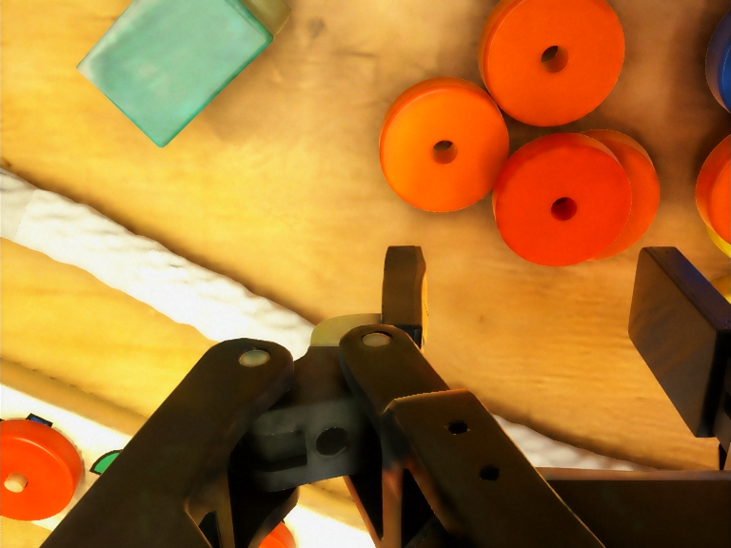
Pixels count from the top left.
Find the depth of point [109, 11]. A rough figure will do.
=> Roughly 21 centimetres from the viewpoint.
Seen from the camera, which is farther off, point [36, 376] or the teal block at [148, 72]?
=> Point [36, 376] is further.
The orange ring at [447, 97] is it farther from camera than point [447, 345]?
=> No.
